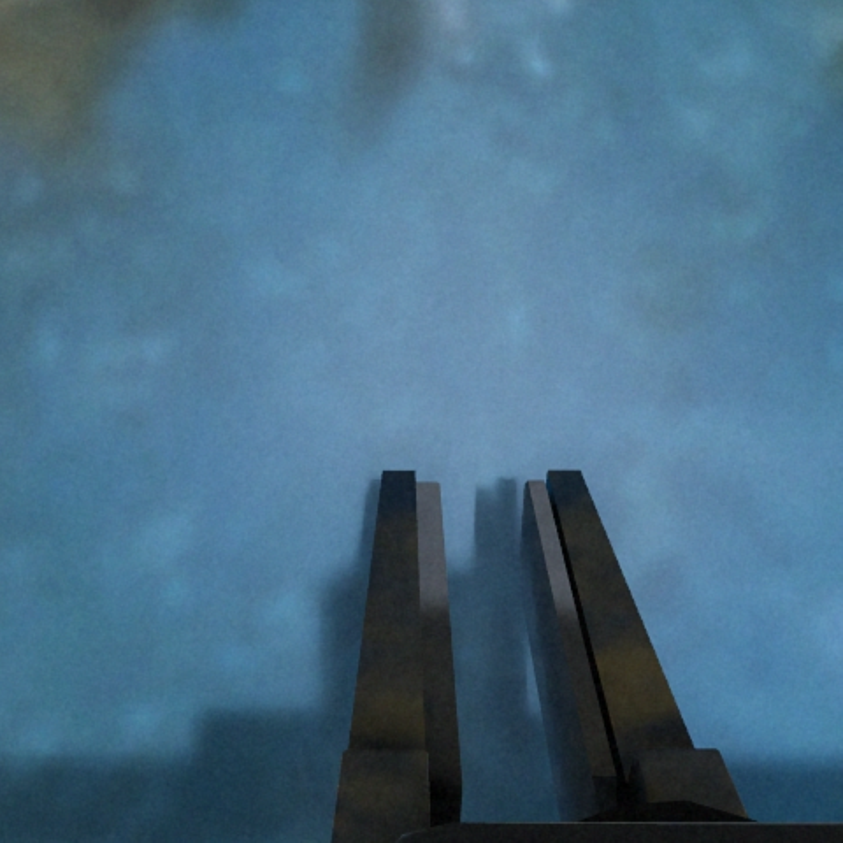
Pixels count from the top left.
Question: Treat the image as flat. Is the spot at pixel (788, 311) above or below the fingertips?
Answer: The spot at pixel (788, 311) appears above the fingertips in the image.

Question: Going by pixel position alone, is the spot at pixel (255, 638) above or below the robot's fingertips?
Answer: The spot at pixel (255, 638) appears below the robot's fingertips in the picture.

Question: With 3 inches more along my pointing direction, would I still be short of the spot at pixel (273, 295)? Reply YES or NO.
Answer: NO

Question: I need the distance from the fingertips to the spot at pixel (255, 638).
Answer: approx 2.2 inches

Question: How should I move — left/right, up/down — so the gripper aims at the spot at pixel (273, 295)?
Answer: Needs 1.2 inches to the left and 0.3 inches up to point at the spot at pixel (273, 295).

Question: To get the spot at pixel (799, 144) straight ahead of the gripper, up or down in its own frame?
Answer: For pointing at the spot at pixel (799, 144), the required vertical shift in the gripper's frame is up.

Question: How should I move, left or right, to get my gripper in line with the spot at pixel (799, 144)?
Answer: Easy: right.

